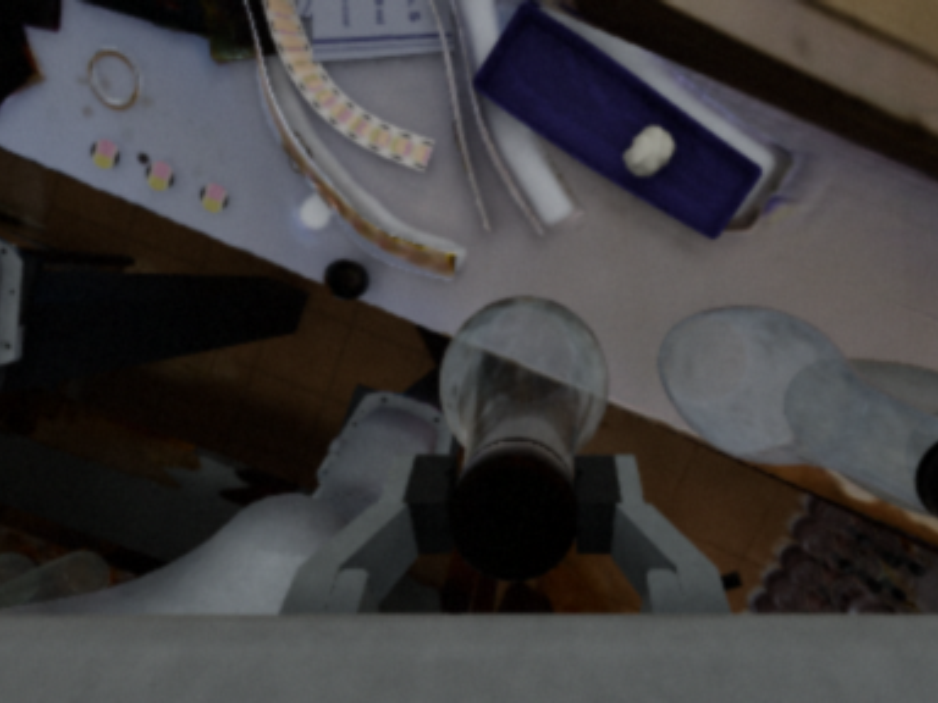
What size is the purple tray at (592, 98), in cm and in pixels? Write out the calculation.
Actual size ≈ 22.5 cm
Opposite edges: (496, 43), (739, 205)
Size in the image = √((739 − 496)² + (205 − 43)²) = 292 px
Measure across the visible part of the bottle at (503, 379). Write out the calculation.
Actual size ≈ 8.2 cm
Opposite edges: (439, 375), (608, 387)
Size in the image = √((608 − 439)² + (387 − 375)²) = 169 px
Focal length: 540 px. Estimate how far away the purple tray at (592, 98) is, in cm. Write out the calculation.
Depth = focal length × actual size / size in the image = 540 × 22.5 / 292 = 41.6 cm
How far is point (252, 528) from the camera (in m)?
0.425
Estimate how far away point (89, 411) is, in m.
1.192
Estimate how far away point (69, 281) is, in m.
0.944
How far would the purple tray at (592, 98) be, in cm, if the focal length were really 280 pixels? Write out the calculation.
Depth = focal length × actual size / size in the image = 280 × 22.5 / 292 = 21.6 cm
